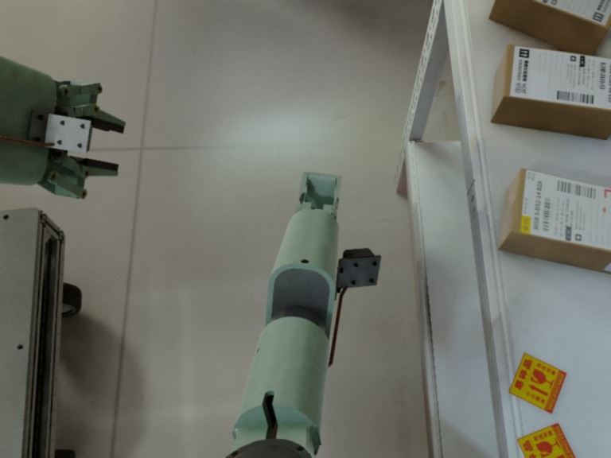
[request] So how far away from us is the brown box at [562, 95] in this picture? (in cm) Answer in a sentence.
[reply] The camera is 75.3 centimetres from the brown box at [562, 95].
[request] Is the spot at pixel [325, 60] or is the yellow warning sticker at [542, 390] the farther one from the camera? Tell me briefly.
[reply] Farther: the spot at pixel [325, 60]
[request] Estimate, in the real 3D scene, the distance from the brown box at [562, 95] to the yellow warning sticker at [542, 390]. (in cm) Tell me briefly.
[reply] About 34.2 centimetres.
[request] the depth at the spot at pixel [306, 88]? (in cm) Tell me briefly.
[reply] 172.2 centimetres.
